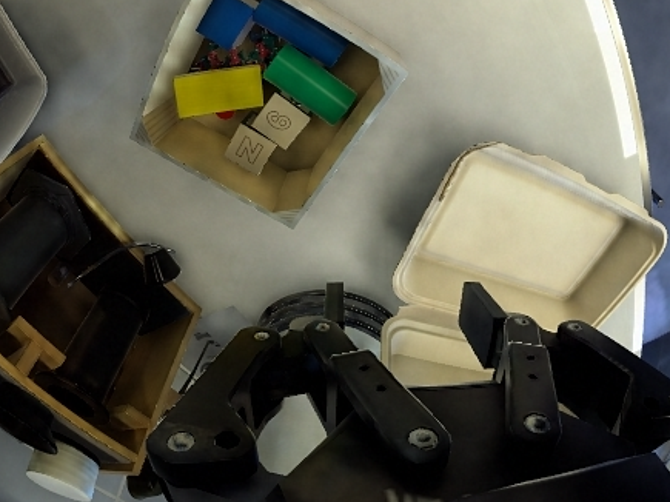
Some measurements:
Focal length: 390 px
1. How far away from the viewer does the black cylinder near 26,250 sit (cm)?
26.4
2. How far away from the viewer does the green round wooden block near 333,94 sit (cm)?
23.1
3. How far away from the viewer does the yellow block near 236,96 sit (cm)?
23.7
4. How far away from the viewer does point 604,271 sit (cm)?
33.0
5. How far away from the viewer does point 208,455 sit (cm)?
6.8
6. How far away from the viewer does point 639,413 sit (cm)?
7.2
